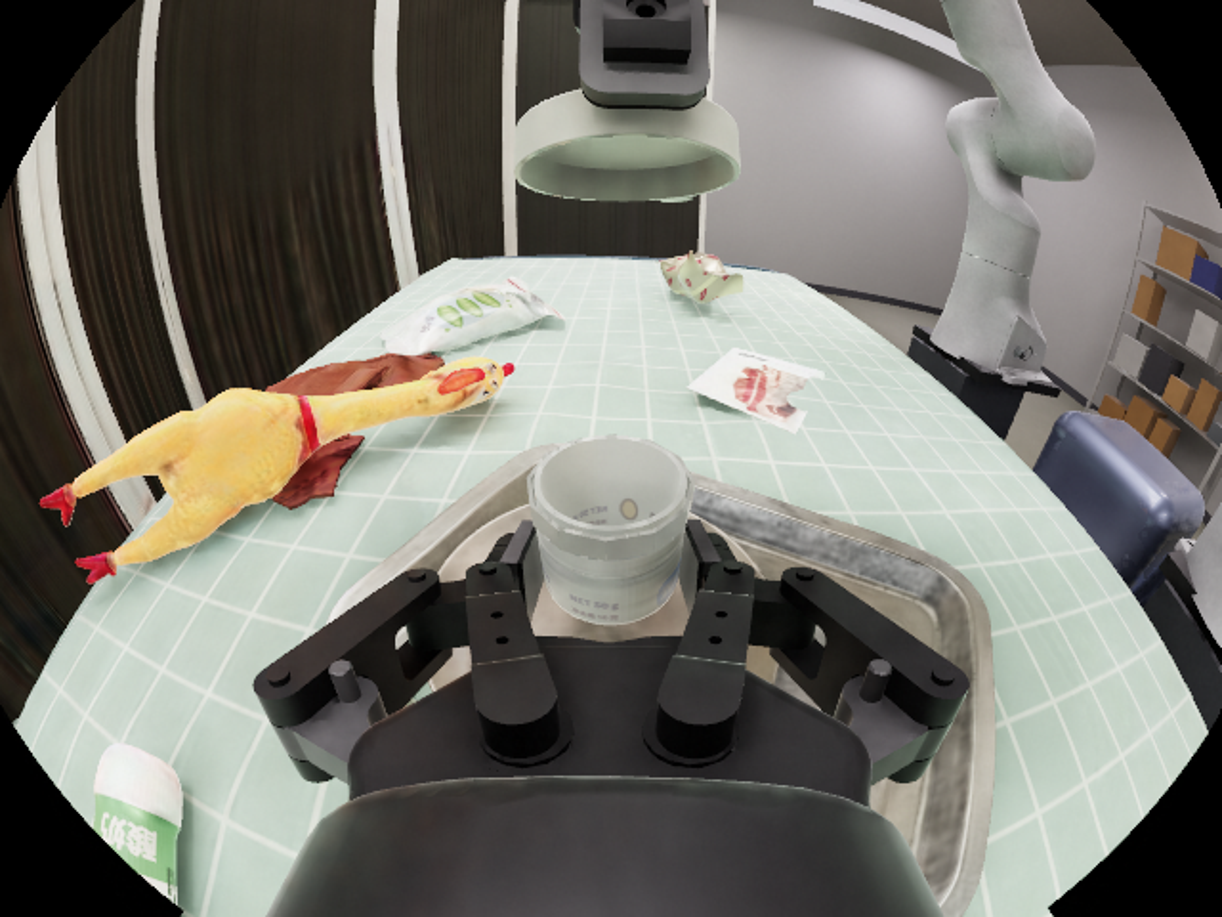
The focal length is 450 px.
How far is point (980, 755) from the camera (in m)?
0.098
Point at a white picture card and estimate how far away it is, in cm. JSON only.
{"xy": [741, 381], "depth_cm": 36.3}
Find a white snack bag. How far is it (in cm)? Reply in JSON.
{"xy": [487, 310], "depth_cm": 42.7}
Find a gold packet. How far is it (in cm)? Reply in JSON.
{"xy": [711, 277], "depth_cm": 51.0}
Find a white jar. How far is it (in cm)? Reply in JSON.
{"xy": [623, 558], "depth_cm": 12.2}
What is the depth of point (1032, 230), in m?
0.344
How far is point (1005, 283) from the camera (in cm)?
39.5
